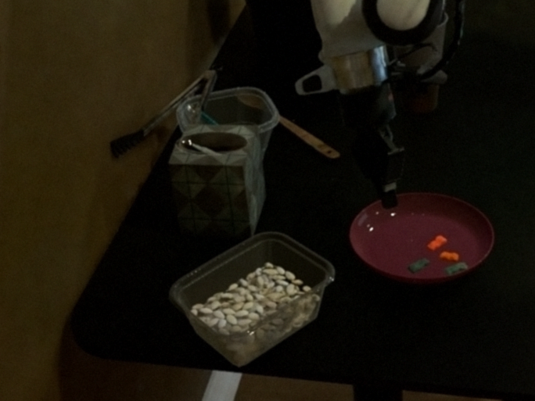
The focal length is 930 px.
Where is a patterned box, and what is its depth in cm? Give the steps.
Pixel: (233, 195)
Opposite edges: (217, 125), (217, 237)
Span in pixels = 237 - 125 = 112 px
True span ~ 16.8 cm
Depth = focal length * true span / span in pixels = 930 * 16.8 / 112 = 139.5 cm
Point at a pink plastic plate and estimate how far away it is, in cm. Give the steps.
Pixel: (397, 247)
Opposite edges: (349, 238), (493, 238)
Span in pixels = 493 - 349 = 144 px
True span ~ 18.9 cm
Depth = focal length * true span / span in pixels = 930 * 18.9 / 144 = 122.1 cm
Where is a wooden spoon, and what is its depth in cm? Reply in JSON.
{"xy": [329, 152], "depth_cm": 154.1}
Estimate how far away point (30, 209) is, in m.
1.158
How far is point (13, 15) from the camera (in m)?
1.104
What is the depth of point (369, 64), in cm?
125.6
